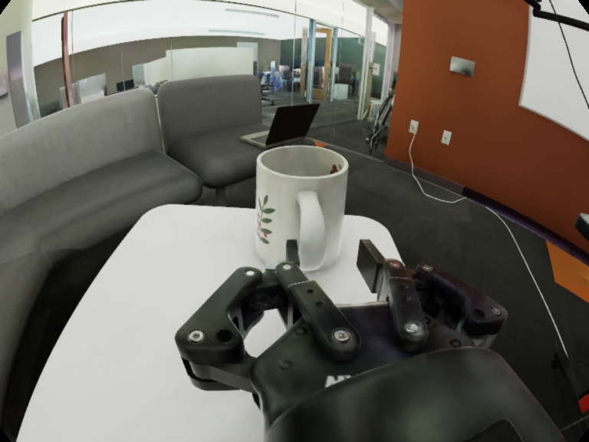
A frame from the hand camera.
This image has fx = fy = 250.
> From this vantage point, how far off is the white cup @ (318, 186)?
approx. 20.0 cm
> From this vantage point, how far off is the point at (139, 291)?
approx. 21.2 cm
> From this vantage point, how far off is the point at (360, 286)?
approx. 23.8 cm
> From this vantage point, how far off is the point at (185, 296)?
approx. 21.5 cm
> Sideways adjustment for the point at (360, 286)?
4.6 cm to the right
